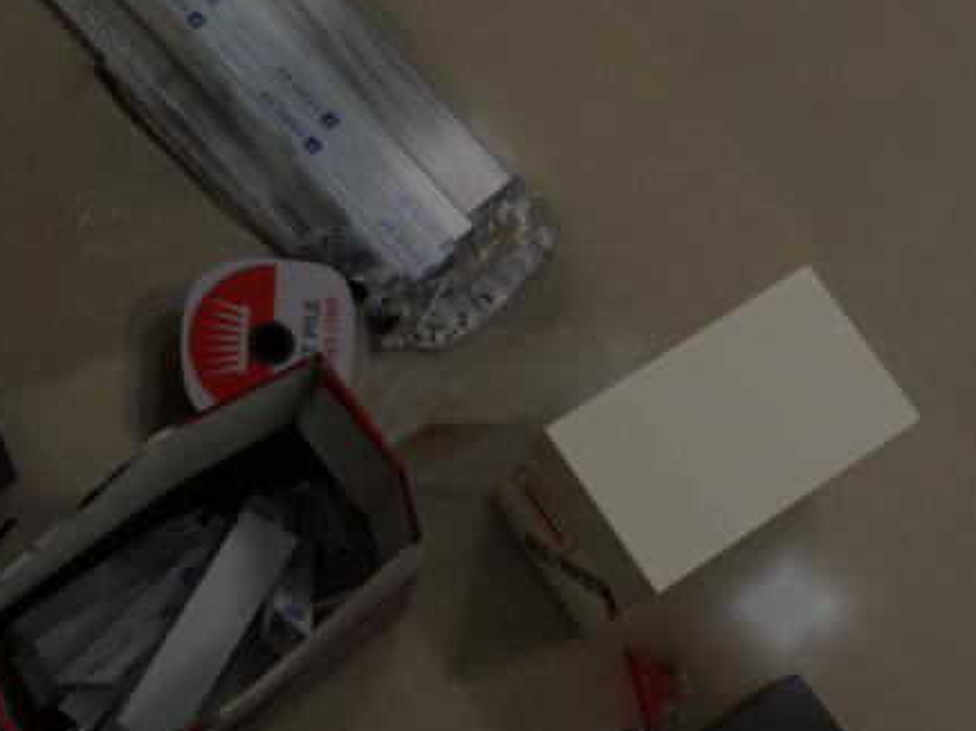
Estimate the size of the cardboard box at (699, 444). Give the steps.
True size ~ 57.8 cm
Edges: (531, 557), (861, 337)
Size in pixels = sqrt((861 - 531)**2 + (557 - 337)**2) = 397 px
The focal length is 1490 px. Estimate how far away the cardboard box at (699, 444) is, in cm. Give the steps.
Depth = focal length * true size / size in pixels = 1490 * 57.8 / 397 = 216.9 cm
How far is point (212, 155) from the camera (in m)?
2.444
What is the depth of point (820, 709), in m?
2.235
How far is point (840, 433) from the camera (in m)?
2.069
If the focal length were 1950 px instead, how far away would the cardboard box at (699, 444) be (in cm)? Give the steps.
Depth = focal length * true size / size in pixels = 1950 * 57.8 / 397 = 283.9 cm
